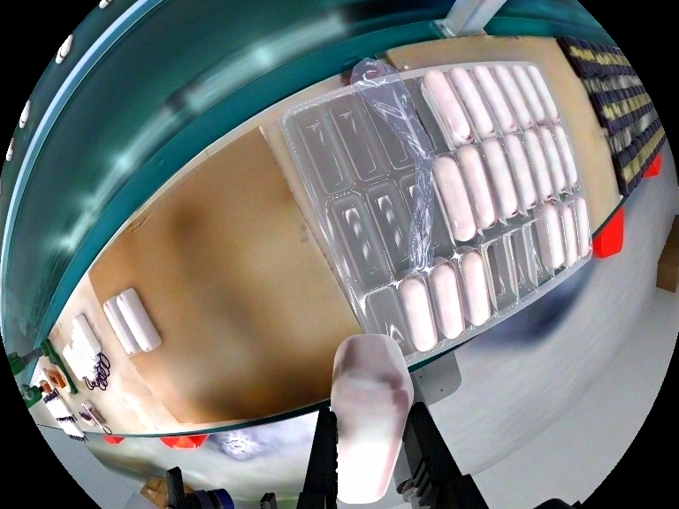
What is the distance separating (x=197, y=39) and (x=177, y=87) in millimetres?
106

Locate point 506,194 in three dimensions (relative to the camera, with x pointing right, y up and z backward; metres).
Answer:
(0.205, 0.074, -0.240)

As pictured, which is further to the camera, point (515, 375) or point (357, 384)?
point (515, 375)

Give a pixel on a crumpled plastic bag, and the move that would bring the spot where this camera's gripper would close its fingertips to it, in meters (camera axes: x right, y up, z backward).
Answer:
(389,101), offset (0.042, 0.232, -0.146)

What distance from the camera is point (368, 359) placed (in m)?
0.08

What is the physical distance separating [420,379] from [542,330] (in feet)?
3.77

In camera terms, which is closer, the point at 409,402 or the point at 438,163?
the point at 409,402

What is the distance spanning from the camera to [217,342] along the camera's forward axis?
31.1cm

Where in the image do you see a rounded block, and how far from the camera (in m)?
(364, 475), 0.074 m

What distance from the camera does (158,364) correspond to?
12.67 inches

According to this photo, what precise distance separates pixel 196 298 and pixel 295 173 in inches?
8.78

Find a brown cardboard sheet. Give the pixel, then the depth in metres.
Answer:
(283,331), 0.307 metres

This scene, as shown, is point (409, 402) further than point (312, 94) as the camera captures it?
No

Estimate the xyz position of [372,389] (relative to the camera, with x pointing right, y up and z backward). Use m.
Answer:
(0.011, -0.044, -0.069)

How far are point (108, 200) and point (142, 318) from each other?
23.4cm

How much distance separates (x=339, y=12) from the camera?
0.804ft

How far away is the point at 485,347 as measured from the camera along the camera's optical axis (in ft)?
3.99

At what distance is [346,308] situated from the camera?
30.1 cm

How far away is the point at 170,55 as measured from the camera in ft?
0.81

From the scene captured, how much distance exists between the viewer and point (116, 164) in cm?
28.0
